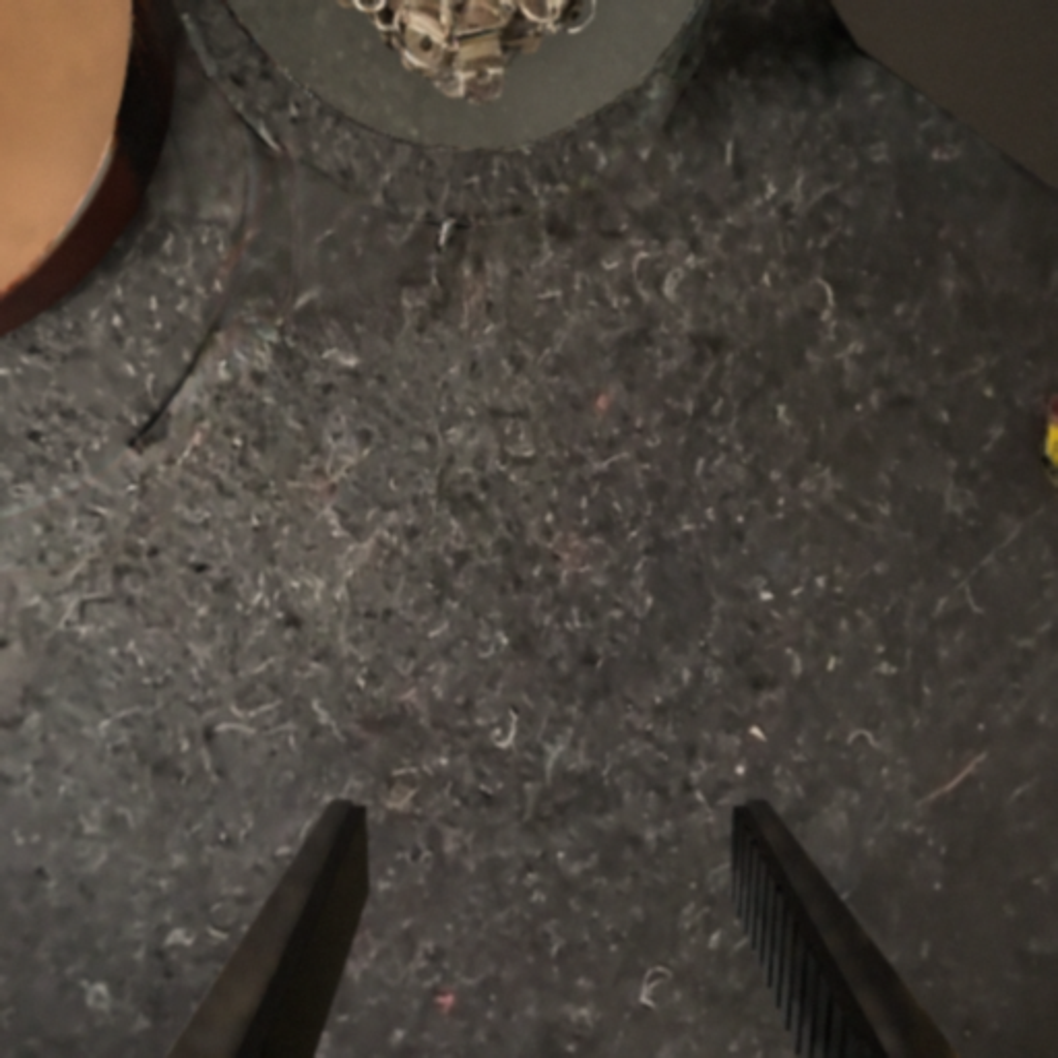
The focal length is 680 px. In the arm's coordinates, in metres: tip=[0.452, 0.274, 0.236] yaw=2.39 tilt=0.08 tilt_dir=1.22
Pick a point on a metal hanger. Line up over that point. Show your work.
Metal hanger: at (437, 23)
Going straight down, the gripper lands at: (527, 594)
Offset right in the picture ≈ -0.032 m
Offset up in the picture ≈ 0.208 m
Picture right, in the arm's axes = (cos(yaw), sin(yaw)) = (cos(2.39), sin(2.39)) = (-0.731, 0.683)
Picture up, in the arm's axes = (-sin(yaw), cos(yaw)) = (-0.683, -0.731)
Move = offset right × picture right + offset up × picture up = -0.032 × (-0.731, 0.683) + 0.208 × (-0.683, -0.731) = (-0.119, -0.174) m
Target = tip + move = (0.452, 0.274) + (-0.119, -0.174) = (0.333, 0.100) m
Distance to move = √((-0.119)² + (-0.174)²) = 0.211 m
Already lined up (within 0.02 m)? 0.211 ≥ 0.02, so no
